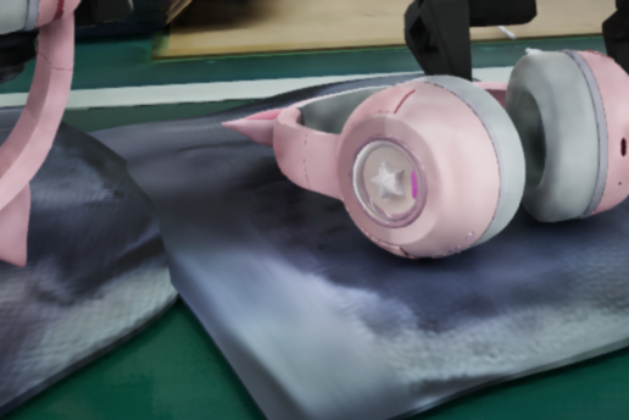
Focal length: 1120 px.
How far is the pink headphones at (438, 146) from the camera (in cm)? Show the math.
Actual span ≈ 8.5 cm
Edges: (425, 77), (460, 251)
Apparent span = √((460 - 425)² + (251 - 77)²) = 177 px
Depth = focal length · actual span / apparent span = 1120 · 8.5 / 177 = 53.8 cm
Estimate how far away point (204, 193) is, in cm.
64.0
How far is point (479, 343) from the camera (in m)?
0.484
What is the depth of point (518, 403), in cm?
45.6
